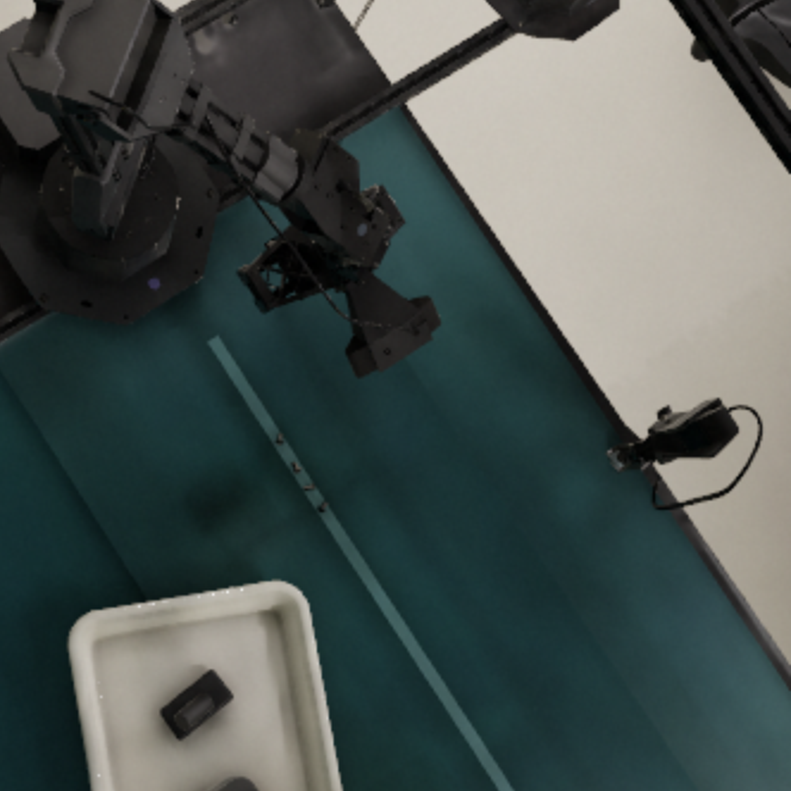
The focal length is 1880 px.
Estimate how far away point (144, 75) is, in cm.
136.9
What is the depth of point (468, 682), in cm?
176.9
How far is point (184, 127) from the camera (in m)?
1.396
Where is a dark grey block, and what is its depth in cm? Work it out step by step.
Pixel: (194, 704)
Endpoints: (168, 726), (223, 682)
Apparent size = √((223 - 168)² + (726 - 682)²) = 70 px
Physical size ≈ 6.4 cm
Depth = focal length · physical size / apparent size = 1880 · 6.4 / 70 = 171.9 cm
